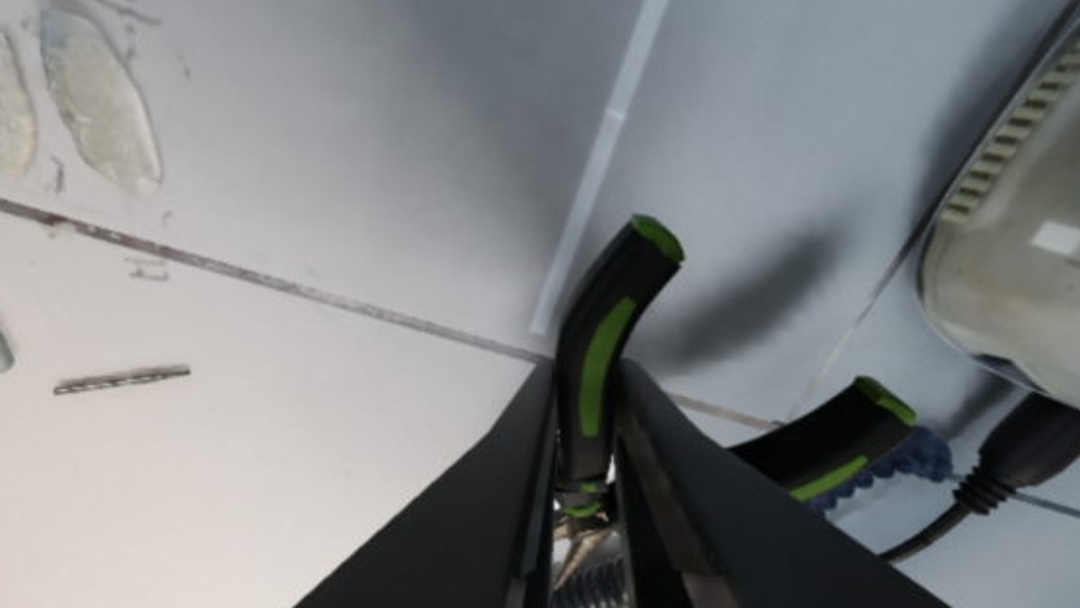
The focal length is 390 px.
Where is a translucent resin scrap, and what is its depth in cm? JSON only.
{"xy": [80, 59], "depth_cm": 8.4}
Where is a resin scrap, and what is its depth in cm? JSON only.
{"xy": [4, 126], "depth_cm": 9.0}
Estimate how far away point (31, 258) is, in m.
0.10
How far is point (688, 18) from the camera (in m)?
0.09
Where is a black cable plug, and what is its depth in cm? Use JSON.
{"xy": [1011, 459], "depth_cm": 11.9}
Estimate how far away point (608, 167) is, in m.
0.10
